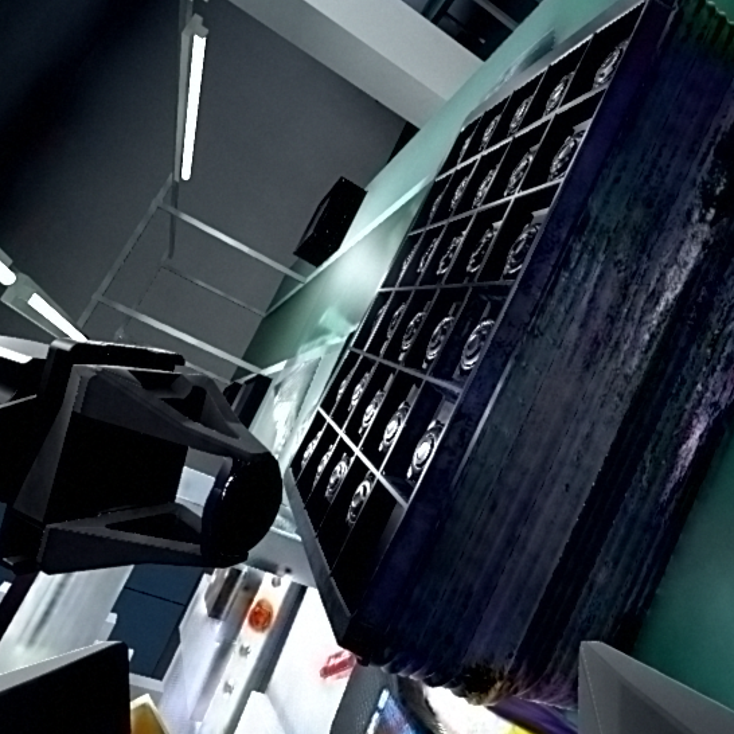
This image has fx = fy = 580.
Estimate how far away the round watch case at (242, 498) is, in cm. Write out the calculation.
Real span ≈ 3.9 cm
Endpoints: (239, 554), (245, 462)
Span in pixels = √((245 - 239)² + (554 - 462)²) = 92 px
Distance from the camera = focal length · real span / span in pixels = 580 · 3.9 / 92 = 24.6 cm
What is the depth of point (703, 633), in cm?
35.2
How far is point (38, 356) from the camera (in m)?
0.28
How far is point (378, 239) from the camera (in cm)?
189.9
